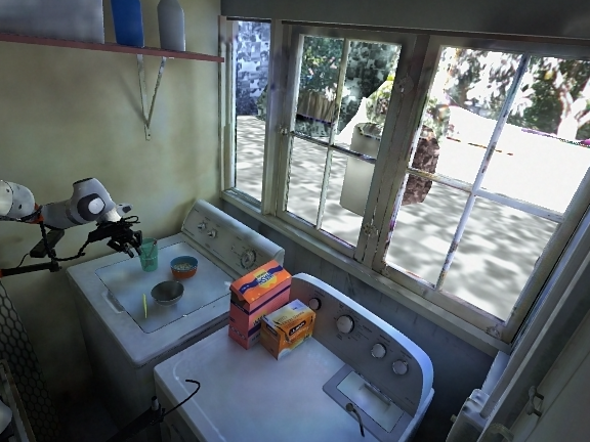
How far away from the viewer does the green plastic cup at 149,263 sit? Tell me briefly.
1.5 meters.
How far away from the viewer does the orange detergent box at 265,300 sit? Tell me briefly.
1.2 meters.
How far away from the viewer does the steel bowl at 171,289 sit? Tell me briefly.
1.4 meters.
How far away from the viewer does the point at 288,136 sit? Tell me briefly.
1.6 meters.
